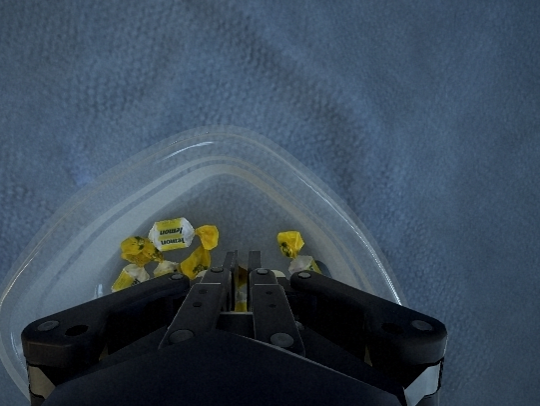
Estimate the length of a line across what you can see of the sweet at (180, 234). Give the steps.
True span ≈ 5.0 cm
Edges: (126, 238), (218, 232)
Apparent span = √((218 - 126)² + (238 - 232)²) = 92 px
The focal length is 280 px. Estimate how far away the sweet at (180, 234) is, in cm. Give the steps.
Distance from the camera = focal length · true span / apparent span = 280 · 5.0 / 92 = 15.2 cm
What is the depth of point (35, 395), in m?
0.08
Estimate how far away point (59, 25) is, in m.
0.15
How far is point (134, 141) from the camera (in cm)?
16.4
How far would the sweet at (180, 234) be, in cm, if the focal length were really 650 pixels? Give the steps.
Distance from the camera = focal length · true span / apparent span = 650 · 5.0 / 92 = 35.3 cm
